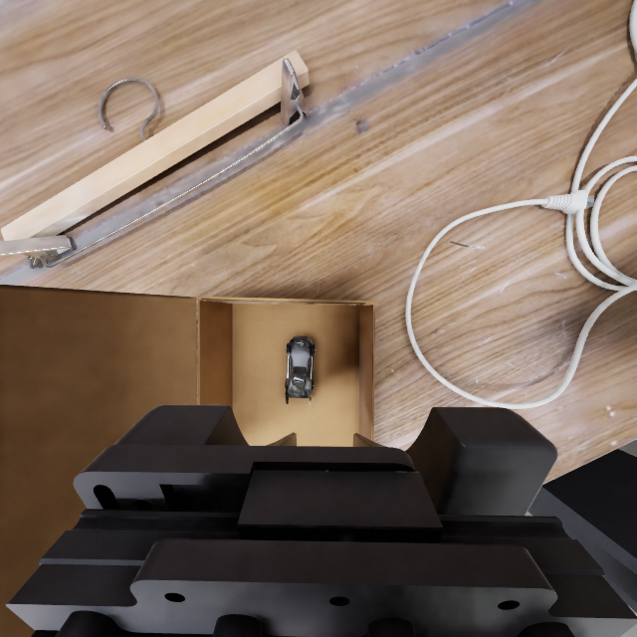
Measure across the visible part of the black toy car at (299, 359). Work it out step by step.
Physical size ≈ 6.4 cm
Edges: (298, 398), (300, 335)
Size in the image = sqrt((300 - 298)^2 + (398 - 335)^2) = 63 px
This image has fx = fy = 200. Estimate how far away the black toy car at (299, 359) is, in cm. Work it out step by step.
Distance = focal length * physical size / size in the image = 200 * 6.4 / 63 = 20.3 cm
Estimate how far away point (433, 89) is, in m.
0.222
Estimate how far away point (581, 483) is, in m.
0.323
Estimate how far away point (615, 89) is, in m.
0.221
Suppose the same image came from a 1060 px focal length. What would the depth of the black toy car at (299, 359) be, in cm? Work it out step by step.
Distance = focal length * physical size / size in the image = 1060 * 6.4 / 63 = 107.7 cm
